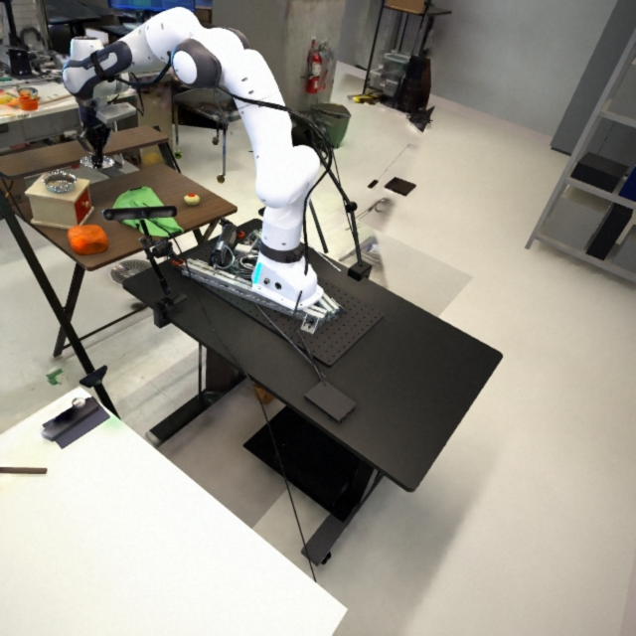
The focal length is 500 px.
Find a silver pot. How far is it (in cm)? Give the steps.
Pixel: (59, 177)
Endpoints: (42, 182), (75, 184)
Span in the image = √((75 − 42)² + (184 − 182)²) = 33 px
True span ≈ 10.7 cm
Distance = focal length × true span / span in the image = 500 × 10.7 / 33 = 162.1 cm
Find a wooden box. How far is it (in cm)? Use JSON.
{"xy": [63, 209], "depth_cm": 157.4}
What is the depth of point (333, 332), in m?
1.423
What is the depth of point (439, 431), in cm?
122.9
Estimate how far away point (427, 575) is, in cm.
166.6
